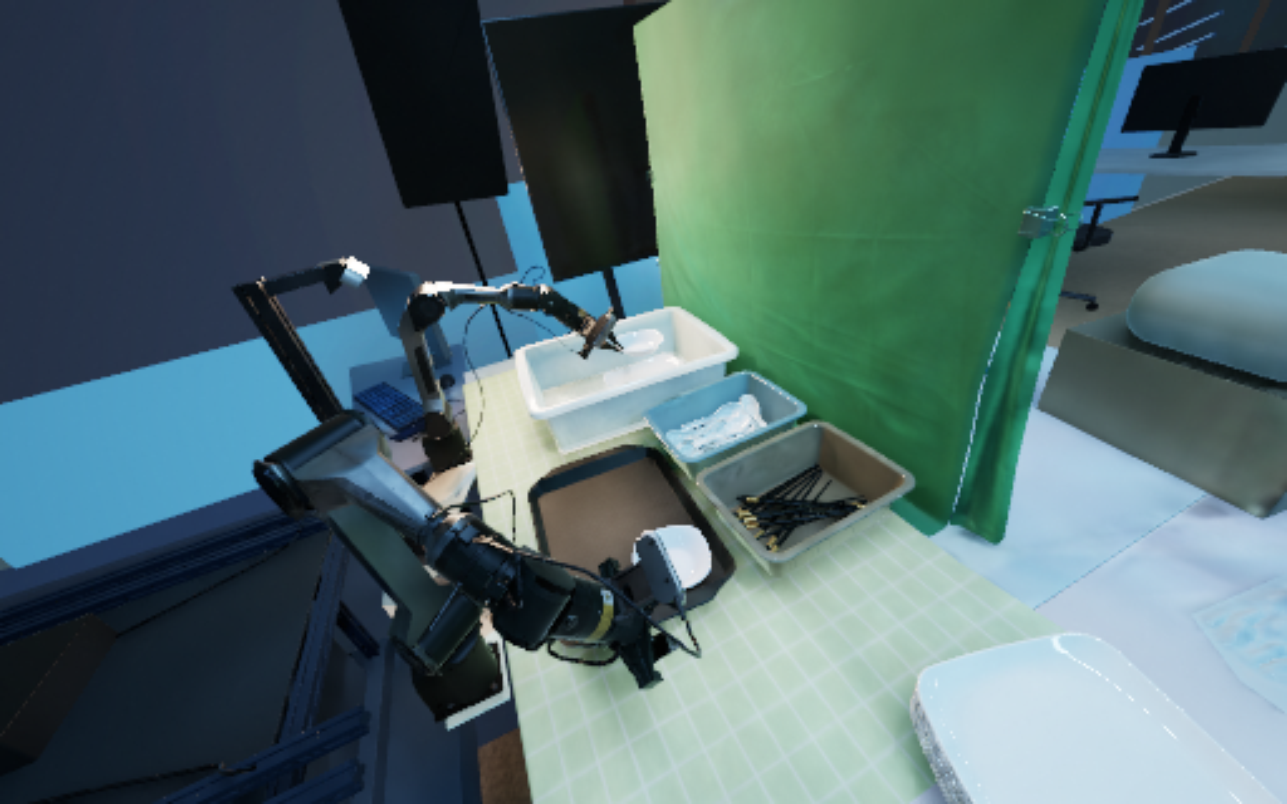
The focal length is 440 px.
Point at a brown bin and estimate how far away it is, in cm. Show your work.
Position in the image: (840, 450)
Opposite edges: (778, 435), (840, 542)
Apparent span = √((840 − 778)² + (542 − 435)²) = 124 px
Physical span ≈ 22.0 cm
Distance = focal length × physical span / apparent span = 440 × 22.0 / 124 = 78.1 cm
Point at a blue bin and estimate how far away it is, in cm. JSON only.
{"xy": [732, 390], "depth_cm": 107.8}
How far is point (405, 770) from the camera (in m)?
1.050
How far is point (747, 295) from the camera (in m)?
1.027
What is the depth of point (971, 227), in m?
0.540
